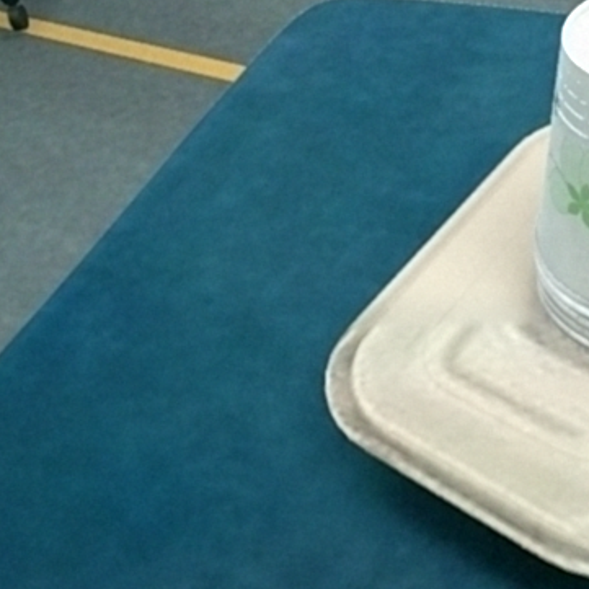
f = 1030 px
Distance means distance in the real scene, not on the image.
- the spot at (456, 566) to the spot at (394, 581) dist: 2.1 cm
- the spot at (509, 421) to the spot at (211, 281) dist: 17.9 cm
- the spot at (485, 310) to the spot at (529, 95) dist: 18.6 cm
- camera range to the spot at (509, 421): 31.1 cm
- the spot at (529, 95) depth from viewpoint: 48.8 cm
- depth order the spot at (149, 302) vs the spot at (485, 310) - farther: The spot at (149, 302)
